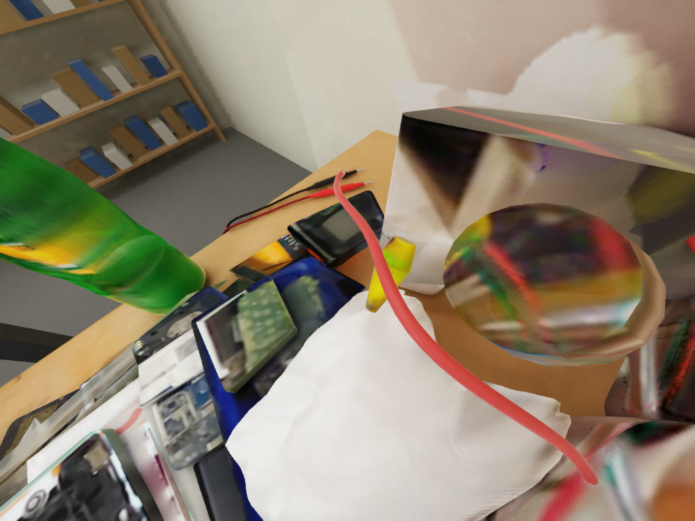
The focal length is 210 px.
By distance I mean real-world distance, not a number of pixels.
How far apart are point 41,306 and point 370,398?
2238mm

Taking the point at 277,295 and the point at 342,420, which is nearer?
the point at 342,420

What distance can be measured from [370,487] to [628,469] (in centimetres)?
11.3

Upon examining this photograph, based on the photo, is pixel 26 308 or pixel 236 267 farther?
pixel 26 308

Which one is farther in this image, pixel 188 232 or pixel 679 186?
pixel 188 232

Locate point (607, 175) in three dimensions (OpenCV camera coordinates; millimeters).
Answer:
(108, -36, 88)

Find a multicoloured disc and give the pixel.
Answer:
(577,271)

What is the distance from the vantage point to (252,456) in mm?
112

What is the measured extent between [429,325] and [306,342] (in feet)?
0.277

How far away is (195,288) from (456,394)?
0.256 meters

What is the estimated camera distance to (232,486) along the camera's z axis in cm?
12.8

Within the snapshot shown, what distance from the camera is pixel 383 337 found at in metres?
0.135

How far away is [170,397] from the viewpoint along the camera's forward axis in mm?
156

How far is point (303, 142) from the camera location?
4.721ft

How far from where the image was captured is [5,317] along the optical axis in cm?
128.6

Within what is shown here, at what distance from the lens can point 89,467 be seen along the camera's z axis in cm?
13.7

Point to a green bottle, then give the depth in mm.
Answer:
(96, 241), 150 mm

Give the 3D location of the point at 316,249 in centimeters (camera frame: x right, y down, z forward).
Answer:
(-2.8, -1.0, 19.3)

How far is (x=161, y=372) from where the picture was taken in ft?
0.528
